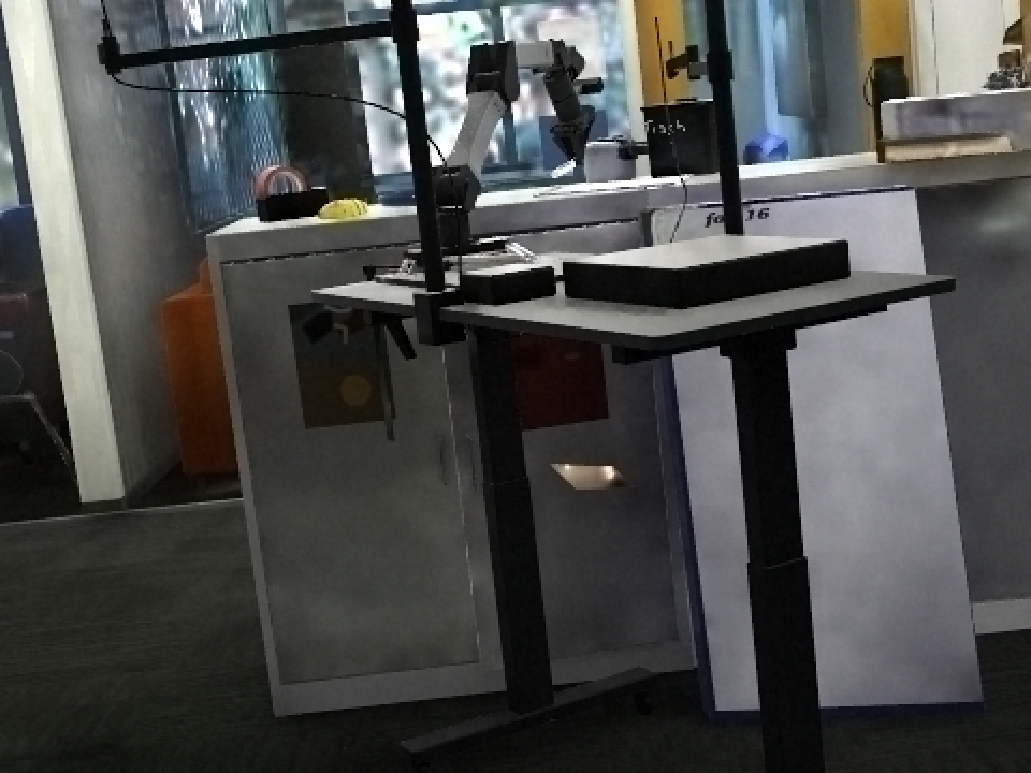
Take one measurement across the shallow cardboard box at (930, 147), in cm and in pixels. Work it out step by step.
Real span ≈ 27.2 cm
Edge pixels: (876, 152), (1009, 141)
Span in the image = √((1009 - 876)² + (152 - 141)²) = 133 px
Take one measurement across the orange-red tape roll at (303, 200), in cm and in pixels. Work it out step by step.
Real span ≈ 15.5 cm
Edge pixels: (257, 196), (326, 187)
Span in the image = √((326 - 257)² + (196 - 187)²) = 70 px
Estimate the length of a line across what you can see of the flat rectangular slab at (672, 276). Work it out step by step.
Real span ≈ 44.9 cm
Edge pixels: (565, 294), (848, 247)
Span in the image = √((848 - 565)² + (294 - 247)²) = 287 px
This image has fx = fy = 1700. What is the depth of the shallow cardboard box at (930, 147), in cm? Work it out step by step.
Distance = focal length × real span / span in the image = 1700 × 27.2 / 133 = 347.7 cm
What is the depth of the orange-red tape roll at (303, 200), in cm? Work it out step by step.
Distance = focal length × real span / span in the image = 1700 × 15.5 / 70 = 376.4 cm
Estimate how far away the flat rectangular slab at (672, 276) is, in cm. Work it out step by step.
Distance = focal length × real span / span in the image = 1700 × 44.9 / 287 = 266.0 cm
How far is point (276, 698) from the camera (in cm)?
367.9
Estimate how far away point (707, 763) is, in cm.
320.2
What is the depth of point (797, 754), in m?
2.572
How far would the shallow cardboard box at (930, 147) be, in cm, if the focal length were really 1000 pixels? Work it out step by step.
Distance = focal length × real span / span in the image = 1000 × 27.2 / 133 = 204.5 cm
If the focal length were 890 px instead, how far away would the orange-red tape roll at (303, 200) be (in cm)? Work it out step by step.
Distance = focal length × real span / span in the image = 890 × 15.5 / 70 = 197.1 cm
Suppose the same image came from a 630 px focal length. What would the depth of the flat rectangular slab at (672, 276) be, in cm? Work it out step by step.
Distance = focal length × real span / span in the image = 630 × 44.9 / 287 = 98.6 cm
